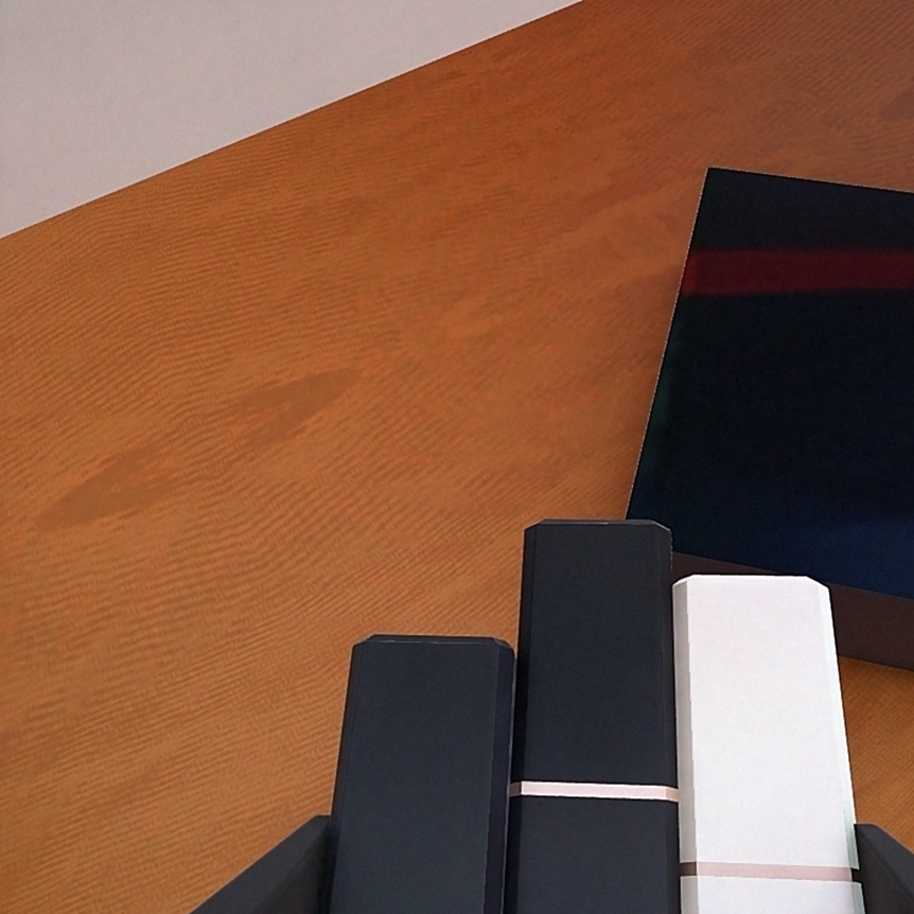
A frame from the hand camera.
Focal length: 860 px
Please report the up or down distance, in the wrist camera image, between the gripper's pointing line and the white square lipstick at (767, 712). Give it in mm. 16 up
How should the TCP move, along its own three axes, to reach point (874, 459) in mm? 62 right, 16 up, 104 forward
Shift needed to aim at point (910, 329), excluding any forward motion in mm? 76 right, 39 up
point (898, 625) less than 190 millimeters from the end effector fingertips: yes
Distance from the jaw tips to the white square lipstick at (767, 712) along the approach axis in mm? 8
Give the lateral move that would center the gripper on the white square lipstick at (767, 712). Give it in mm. 21 right
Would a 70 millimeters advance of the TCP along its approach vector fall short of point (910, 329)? yes
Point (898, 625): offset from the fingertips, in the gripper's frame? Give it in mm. 67 right, 15 down, 85 forward
